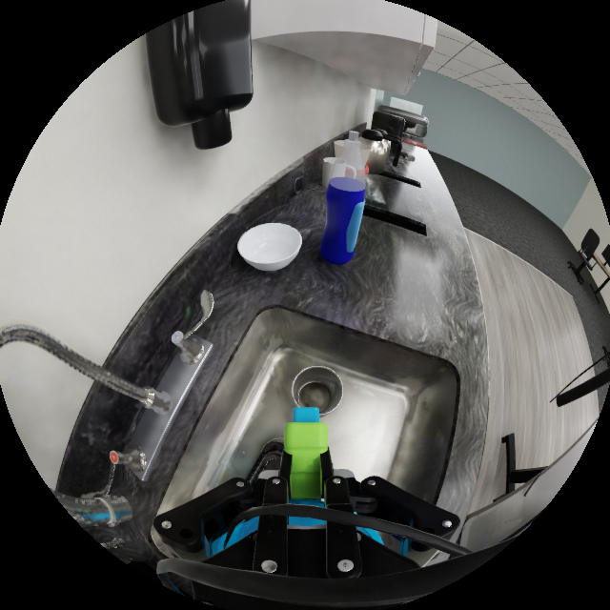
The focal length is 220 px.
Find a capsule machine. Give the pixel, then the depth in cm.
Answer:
[391, 121], 82.8 cm

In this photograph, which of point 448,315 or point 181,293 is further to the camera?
point 448,315

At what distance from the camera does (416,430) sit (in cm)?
36.2

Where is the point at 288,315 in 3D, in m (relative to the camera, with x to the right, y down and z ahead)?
(-0.032, 0.021, 0.411)

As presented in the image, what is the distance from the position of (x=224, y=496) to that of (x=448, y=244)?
2.301ft

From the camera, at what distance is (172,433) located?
250 millimetres

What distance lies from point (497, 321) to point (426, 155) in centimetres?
144.9

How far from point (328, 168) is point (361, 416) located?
0.71 metres

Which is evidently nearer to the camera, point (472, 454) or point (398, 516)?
point (398, 516)

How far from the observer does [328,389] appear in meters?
0.43

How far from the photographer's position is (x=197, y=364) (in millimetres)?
306

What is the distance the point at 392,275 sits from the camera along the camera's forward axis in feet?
1.44

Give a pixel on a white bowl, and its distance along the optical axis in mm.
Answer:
(268, 250), 468 mm

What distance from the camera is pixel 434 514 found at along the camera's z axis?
50 mm

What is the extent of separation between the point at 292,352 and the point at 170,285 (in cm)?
29.9

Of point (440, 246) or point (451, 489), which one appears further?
point (440, 246)

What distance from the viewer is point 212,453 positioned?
1.045 ft

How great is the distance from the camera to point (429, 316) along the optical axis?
38.2 cm

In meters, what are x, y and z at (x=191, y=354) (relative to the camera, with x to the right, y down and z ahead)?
(-0.174, 0.075, 0.295)

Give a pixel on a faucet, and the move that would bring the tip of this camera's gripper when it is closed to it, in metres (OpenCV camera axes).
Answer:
[138, 461], offset (-0.247, 0.121, 0.061)

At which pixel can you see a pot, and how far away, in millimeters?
[373, 161], 731 millimeters

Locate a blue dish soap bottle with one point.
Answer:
(335, 243)
